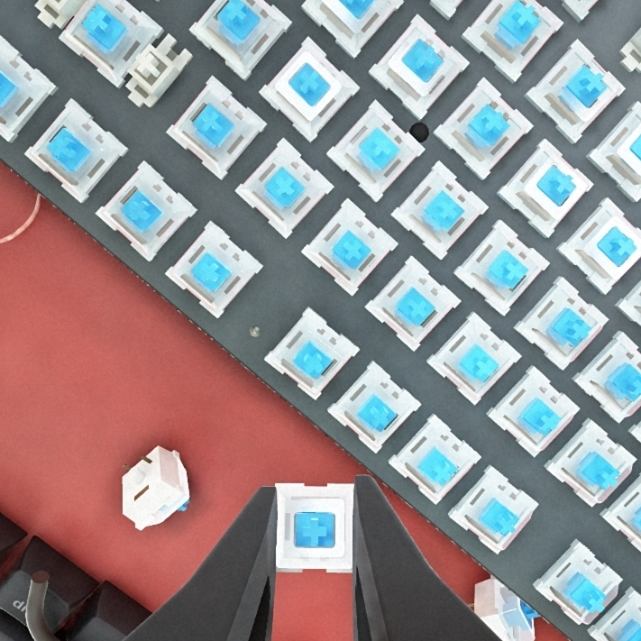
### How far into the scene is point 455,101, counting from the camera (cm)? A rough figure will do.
13

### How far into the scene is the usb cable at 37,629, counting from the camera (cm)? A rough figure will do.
16

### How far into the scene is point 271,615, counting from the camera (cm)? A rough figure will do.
10

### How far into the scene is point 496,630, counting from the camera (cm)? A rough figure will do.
16

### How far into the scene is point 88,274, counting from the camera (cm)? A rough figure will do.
16

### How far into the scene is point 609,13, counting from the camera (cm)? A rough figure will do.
13

